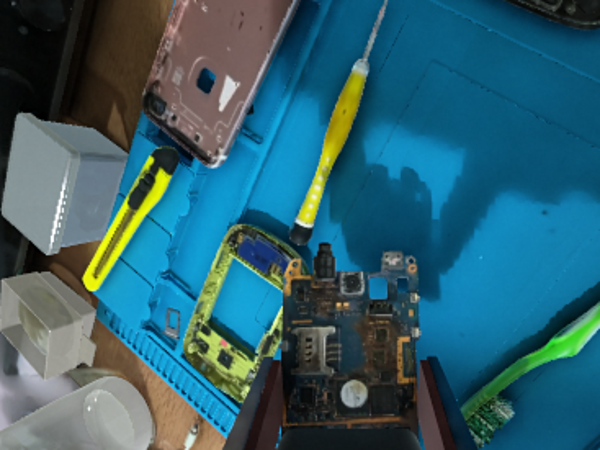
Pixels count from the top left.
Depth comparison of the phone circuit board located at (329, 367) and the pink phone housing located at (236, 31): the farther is the pink phone housing.
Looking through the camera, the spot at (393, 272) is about 0.153 m away.
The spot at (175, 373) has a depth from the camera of 0.286 m.
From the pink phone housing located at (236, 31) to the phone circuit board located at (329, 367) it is 0.173 m.
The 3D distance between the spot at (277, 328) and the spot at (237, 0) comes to 0.177 m.
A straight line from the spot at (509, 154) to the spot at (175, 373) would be 0.258 m long.
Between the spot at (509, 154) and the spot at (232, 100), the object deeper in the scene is the spot at (232, 100).
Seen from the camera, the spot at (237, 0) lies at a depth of 0.211 m.
